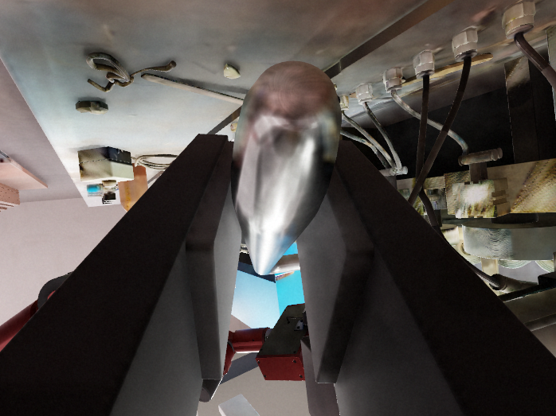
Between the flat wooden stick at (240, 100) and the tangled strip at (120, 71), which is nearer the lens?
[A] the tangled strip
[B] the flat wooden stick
A
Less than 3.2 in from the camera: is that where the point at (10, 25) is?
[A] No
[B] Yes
A
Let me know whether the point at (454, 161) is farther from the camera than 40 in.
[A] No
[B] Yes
A
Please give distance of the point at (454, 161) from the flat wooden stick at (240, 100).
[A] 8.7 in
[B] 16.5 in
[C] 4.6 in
B
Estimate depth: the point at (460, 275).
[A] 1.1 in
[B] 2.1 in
A
